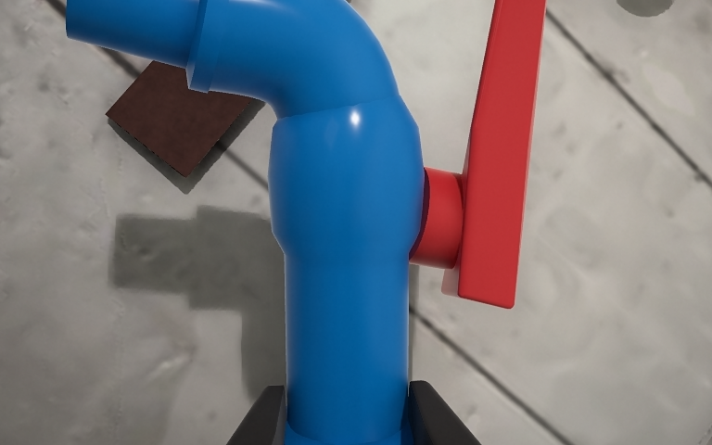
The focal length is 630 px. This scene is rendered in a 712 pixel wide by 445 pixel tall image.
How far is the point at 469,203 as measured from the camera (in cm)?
10.0

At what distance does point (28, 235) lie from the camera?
145 mm

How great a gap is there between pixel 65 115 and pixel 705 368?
18.8cm

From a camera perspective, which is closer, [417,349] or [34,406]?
[34,406]

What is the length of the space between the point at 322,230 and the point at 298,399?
29 mm

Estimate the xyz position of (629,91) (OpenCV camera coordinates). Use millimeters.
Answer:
(79, -38, 182)

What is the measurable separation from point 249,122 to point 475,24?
67 millimetres

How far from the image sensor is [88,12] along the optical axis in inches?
3.40

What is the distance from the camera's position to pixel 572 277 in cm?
17.6

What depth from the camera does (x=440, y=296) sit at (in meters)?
0.167

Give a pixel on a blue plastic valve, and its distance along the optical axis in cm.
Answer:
(320, 71), 9.2 cm

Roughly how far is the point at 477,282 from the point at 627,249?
98 mm

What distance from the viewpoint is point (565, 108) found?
6.97 inches

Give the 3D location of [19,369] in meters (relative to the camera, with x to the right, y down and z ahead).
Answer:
(-0.077, 0.034, 0.144)

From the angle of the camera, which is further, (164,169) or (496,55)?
(164,169)

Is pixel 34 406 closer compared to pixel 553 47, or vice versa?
pixel 34 406

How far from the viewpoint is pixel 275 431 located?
3.48 inches

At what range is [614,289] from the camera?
0.179 m
